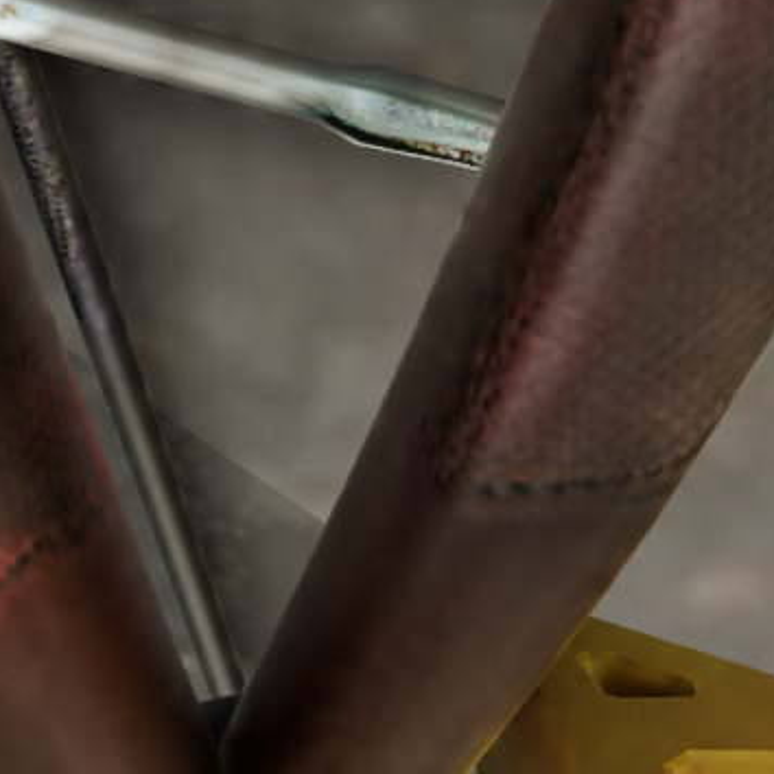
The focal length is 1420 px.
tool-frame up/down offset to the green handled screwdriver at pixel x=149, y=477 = 30 mm down
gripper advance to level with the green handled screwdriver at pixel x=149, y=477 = 57 mm
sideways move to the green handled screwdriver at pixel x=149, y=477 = 7 mm to the left
